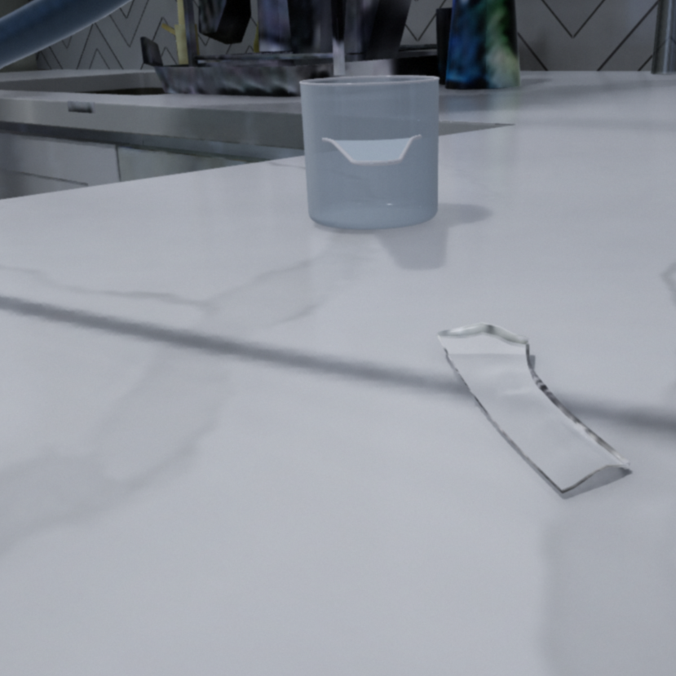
Operator: If I drew a straight line from the frosted measuring scoop seen at (366, 157) to the spot at pixel (603, 663), how long would it be in m?
Robot: 0.187 meters
Operator: Which of the frosted measuring scoop seen at (366, 157) and the spot at pixel (186, 136) is at the front, depth-wise?
Robot: the frosted measuring scoop seen at (366, 157)
Operator: How far off is the spot at pixel (675, 446) from whoever took this picture in m?
Robot: 0.151 meters
Operator: Tell me the distance from the viewpoint to the spot at pixel (415, 234). (Unit: m)
Robot: 0.316 meters
Operator: Give the depth of the spot at pixel (659, 271) relative to the camera. (Unit: m)
Robot: 0.257 meters
Operator: The spot at pixel (603, 663) is how far from the camera in m?
Robot: 0.102 meters
Operator: Who's closer to the camera, the spot at pixel (649, 54) or the spot at pixel (265, 241)?
Robot: the spot at pixel (265, 241)
